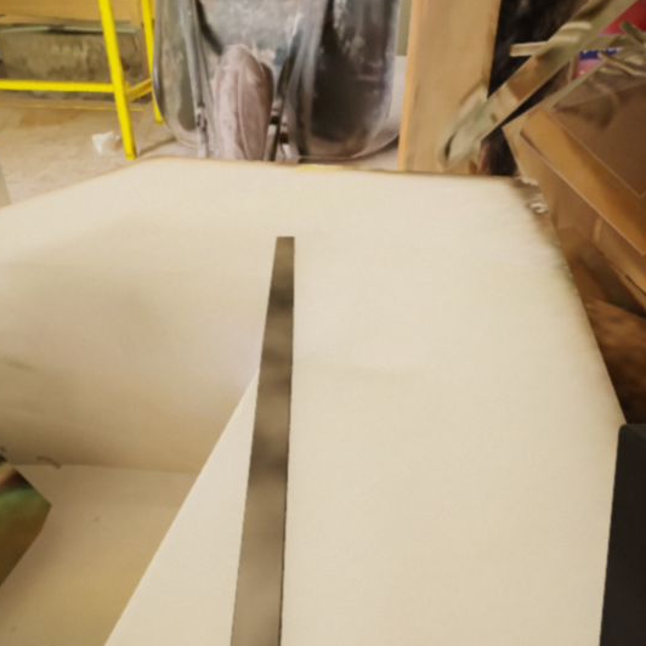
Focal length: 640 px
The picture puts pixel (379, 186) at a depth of 26.0 cm.
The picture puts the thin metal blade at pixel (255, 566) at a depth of 11.4 cm.
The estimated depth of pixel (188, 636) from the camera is 10.7 cm.
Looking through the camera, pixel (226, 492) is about 13.2 cm away.
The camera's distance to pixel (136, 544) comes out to 21.5 cm.
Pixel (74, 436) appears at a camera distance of 23.7 cm.
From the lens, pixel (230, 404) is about 22.2 cm away.
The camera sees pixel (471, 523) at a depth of 12.6 cm.
